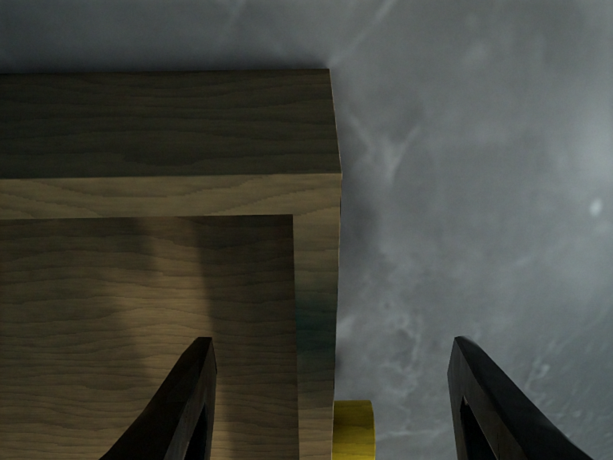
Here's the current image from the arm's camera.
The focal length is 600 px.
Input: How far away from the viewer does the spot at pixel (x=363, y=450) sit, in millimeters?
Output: about 167mm
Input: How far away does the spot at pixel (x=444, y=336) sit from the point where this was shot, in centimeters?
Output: about 18.1cm
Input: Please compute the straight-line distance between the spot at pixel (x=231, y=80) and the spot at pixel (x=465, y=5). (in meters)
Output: about 0.049m
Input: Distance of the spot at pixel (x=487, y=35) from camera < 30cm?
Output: yes
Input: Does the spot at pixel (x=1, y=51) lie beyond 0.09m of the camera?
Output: yes
